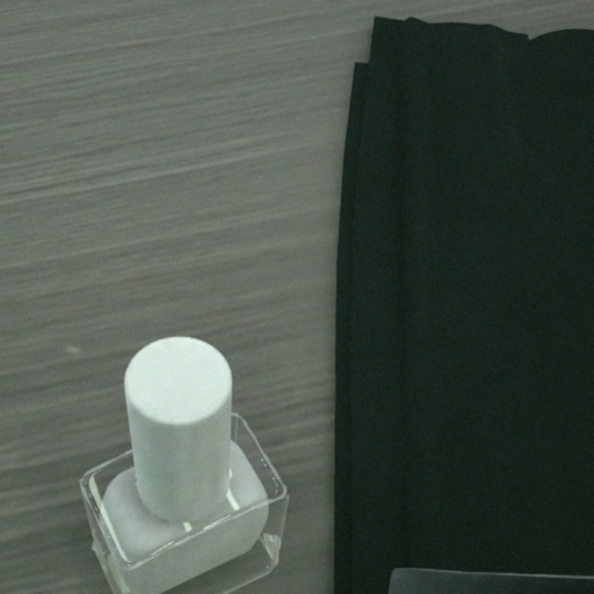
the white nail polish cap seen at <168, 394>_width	15 mm
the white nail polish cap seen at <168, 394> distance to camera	134 mm
